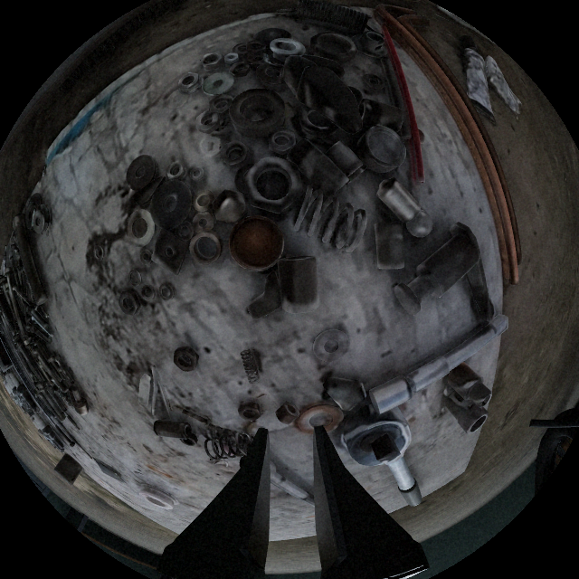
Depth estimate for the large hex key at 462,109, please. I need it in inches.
about 2.9 inches
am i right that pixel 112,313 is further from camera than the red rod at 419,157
yes
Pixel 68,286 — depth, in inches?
about 4.0 inches
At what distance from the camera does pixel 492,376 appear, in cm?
about 13.9 centimetres
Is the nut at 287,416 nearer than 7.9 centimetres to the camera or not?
no
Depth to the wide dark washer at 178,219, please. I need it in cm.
about 9.4 centimetres
